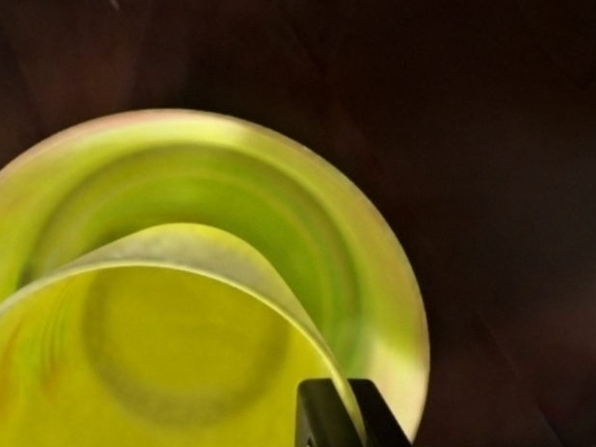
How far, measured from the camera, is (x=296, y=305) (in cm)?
15.5

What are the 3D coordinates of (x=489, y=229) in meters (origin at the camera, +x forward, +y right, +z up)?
(0.244, 0.051, -0.002)

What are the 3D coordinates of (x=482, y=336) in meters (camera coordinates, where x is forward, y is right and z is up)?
(0.250, 0.052, -0.032)

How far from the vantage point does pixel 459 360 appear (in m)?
0.251

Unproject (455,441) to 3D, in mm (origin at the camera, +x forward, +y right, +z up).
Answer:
(256, 46, -64)

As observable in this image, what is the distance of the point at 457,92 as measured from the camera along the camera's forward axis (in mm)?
237

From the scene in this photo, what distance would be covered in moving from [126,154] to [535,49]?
4.27 inches

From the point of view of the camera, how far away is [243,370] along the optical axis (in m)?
0.229

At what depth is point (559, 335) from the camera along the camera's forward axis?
250mm

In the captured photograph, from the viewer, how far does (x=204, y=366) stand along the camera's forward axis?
0.228m

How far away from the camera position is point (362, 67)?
23.5cm

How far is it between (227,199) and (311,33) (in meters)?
0.048

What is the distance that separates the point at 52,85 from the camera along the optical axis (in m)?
0.233

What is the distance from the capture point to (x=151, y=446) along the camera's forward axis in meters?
0.215
